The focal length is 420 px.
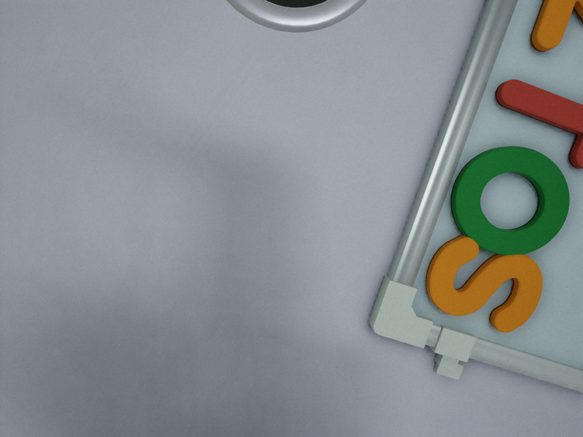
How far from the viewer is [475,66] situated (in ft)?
0.485

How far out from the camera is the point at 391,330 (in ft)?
0.520

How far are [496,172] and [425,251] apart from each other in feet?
0.125

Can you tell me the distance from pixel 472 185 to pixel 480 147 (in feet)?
0.050

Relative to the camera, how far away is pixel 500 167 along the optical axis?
0.492 ft

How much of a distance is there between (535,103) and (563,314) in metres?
0.082

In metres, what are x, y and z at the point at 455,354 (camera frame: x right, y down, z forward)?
(0.063, 0.053, 0.160)

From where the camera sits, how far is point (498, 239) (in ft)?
0.503

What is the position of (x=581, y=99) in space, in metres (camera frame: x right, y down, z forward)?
(0.106, -0.043, 0.152)

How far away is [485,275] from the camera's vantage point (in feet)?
0.509

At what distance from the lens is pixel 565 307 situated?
16.2cm

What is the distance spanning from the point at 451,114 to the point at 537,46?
37mm

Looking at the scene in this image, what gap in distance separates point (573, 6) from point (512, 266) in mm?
93

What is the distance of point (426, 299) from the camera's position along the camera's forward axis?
16.1 cm

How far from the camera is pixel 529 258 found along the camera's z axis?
15.5 centimetres

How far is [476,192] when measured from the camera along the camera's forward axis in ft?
0.496

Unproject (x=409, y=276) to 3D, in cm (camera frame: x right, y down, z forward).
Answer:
(4.5, 2.2, 15.7)

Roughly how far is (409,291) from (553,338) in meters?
0.062
